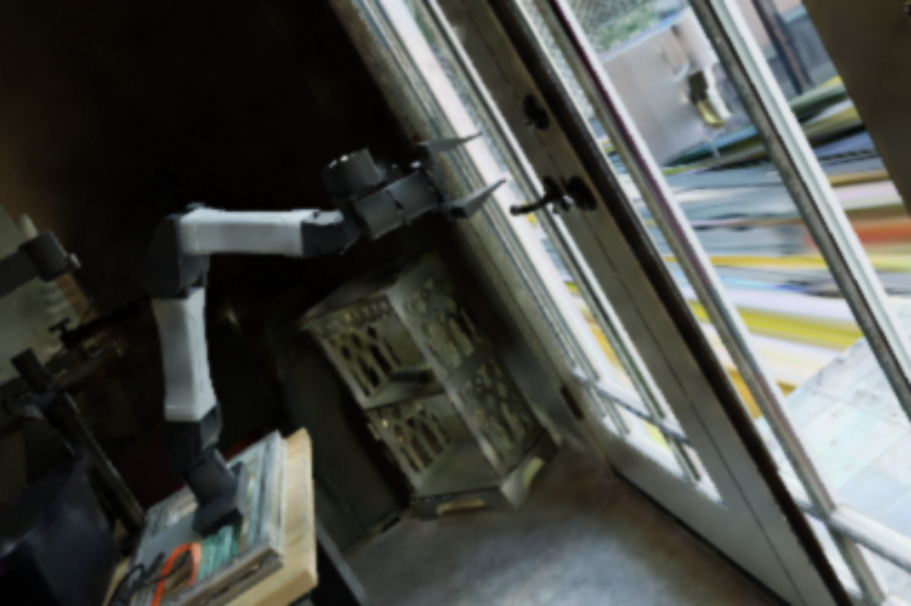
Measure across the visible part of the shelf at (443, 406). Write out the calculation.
Actual size ~ 80.4 cm
Edge pixels: (358, 274), (510, 510)
Apparent size = sqrt((510 - 358)**2 + (510 - 274)**2) = 281 px
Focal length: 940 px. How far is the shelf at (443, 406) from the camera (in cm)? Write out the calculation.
Depth = focal length * actual size / apparent size = 940 * 80.4 / 281 = 269.0 cm
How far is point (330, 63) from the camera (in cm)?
292.1
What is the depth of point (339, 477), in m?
2.823
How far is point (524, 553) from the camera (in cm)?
238.5
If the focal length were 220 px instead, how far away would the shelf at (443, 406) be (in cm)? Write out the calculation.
Depth = focal length * actual size / apparent size = 220 * 80.4 / 281 = 62.9 cm
